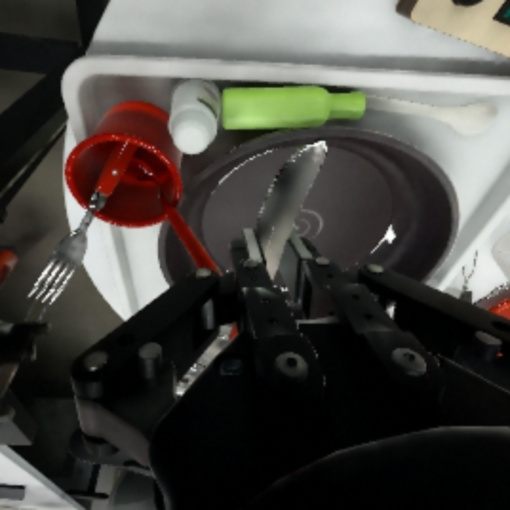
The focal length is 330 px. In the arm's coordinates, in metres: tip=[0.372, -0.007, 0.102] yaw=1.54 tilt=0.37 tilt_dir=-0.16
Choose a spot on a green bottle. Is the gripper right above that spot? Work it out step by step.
Green bottle: pixel (259, 101)
Where the gripper would land: (249, 128)
Error right in the image ≈ 0.006 m
Error up in the image ≈ 0.021 m
Image right, in the arm's axes = (cos(yaw), sin(yaw)) = (cos(1.54), sin(1.54)) = (0.031, 1.000)
Image up, in the arm's axes = (-sin(yaw), cos(yaw)) = (-1.000, 0.031)
Move = error right · image right + error up · image up = 0.006 · (0.031, 1.000) + 0.021 · (-1.000, 0.031) = (-0.021, 0.007) m
New position = tip + move = (0.372, -0.007) + (-0.021, 0.007) = (0.351, 0.000) m
Length of the move = √((-0.021)² + 0.007²) = 0.022 m
Lined up (within 0.02 m)? 0.022 ≥ 0.02, so no
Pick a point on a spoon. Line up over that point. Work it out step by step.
Spoon: pixel (476, 120)
Where the gripper would land: (249, 128)
Error right in the image ≈ 0.217 m
Error up in the image ≈ -0.007 m (measured parallel to the ground, though from here the point appears above the landing spot)
Image right, in the arm's axes = (cos(yaw), sin(yaw)) = (cos(1.54), sin(1.54)) = (0.031, 1.000)
Image up, in the arm's axes = (-sin(yaw), cos(yaw)) = (-1.000, 0.031)
Move = error right · image right + error up · image up = 0.217 · (0.031, 1.000) + (-0.007) · (-1.000, 0.031) = (0.014, 0.217) m
New position = tip + move = (0.372, -0.007) + (0.014, 0.217) = (0.386, 0.210) m
Length of the move = √(0.014² + 0.217²) = 0.217 m
Lined up before moving (within 0.02 m)? 0.217 ≥ 0.02, so no
